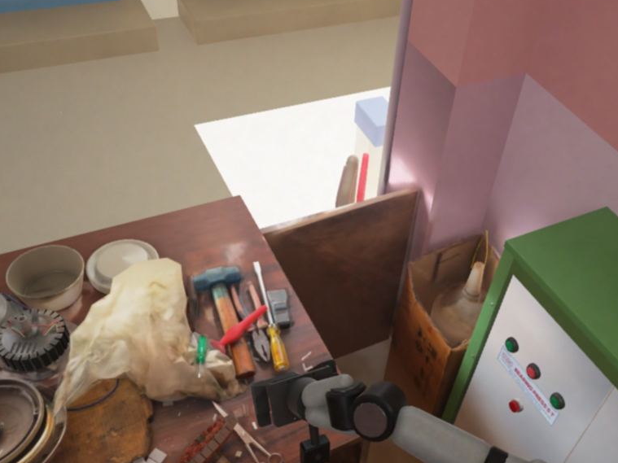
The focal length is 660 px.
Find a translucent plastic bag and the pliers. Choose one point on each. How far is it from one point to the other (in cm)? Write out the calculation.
Translucent plastic bag: at (143, 339), depth ~ 118.9 cm
Pliers: at (262, 341), depth ~ 132.9 cm
Gap across the image ~ 18.7 cm
Depth gap = 132.9 - 118.9 = 14.0 cm
Distance = sqrt(gap across the image**2 + depth gap**2) = sqrt(18.7**2 + 14.0**2) = 23.4 cm
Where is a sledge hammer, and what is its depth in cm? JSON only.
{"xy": [221, 275], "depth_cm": 140.4}
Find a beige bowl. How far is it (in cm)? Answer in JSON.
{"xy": [39, 268], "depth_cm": 137.9}
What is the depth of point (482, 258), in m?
2.00
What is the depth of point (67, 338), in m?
1.18
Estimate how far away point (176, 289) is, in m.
1.28
